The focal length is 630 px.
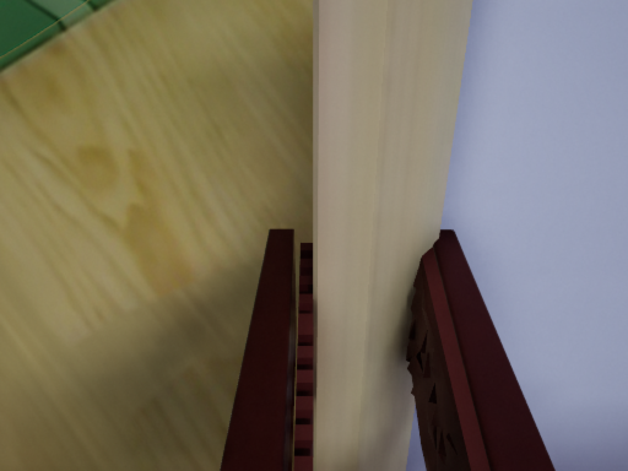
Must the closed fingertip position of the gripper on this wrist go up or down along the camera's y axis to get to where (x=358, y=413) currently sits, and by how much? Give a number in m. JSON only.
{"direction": "down", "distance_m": 0.020}

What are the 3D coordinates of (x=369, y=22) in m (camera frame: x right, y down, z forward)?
(0.006, -0.022, 0.064)

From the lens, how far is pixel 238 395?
0.234ft

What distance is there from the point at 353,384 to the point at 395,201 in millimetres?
31

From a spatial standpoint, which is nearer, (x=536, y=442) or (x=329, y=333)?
(x=536, y=442)

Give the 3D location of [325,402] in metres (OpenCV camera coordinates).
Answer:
(0.002, 0.026, 0.098)

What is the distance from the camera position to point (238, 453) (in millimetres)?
65

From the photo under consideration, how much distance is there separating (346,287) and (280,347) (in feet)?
0.043

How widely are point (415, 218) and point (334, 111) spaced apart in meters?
0.024

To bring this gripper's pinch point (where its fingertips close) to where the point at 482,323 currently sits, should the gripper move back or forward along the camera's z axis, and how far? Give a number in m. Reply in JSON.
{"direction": "back", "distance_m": 0.023}

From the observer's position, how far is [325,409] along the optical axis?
9.9 centimetres

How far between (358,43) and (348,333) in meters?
0.041

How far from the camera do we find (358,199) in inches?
3.01

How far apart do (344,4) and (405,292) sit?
0.046 metres

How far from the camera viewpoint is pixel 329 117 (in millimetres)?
70

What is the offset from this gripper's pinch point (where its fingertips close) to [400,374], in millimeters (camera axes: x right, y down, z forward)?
(7, 15, 2)

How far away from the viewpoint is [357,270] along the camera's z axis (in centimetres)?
8.3

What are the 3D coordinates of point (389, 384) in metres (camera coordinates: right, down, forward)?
(0.012, 0.024, 0.104)

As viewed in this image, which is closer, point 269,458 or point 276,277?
point 269,458

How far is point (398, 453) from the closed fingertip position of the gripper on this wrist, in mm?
39

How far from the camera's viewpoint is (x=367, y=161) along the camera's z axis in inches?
2.89

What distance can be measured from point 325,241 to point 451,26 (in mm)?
30

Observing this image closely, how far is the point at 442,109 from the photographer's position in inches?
3.17

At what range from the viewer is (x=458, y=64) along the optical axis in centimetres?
7.9
